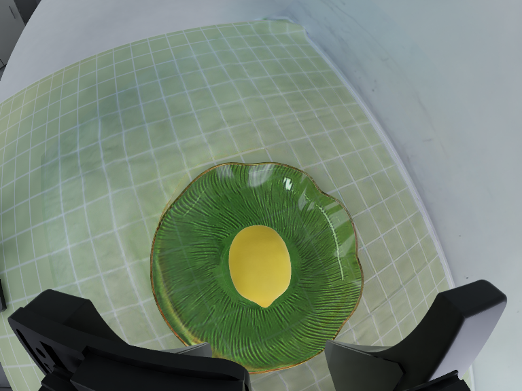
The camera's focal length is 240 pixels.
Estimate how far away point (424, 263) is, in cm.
31.3
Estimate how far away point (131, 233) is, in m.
0.252
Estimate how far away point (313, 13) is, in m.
0.402
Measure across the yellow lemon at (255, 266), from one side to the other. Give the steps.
Real size ≈ 5.9 cm
Edges: (229, 266), (290, 266)
Apparent size = 290 - 229 = 61 px
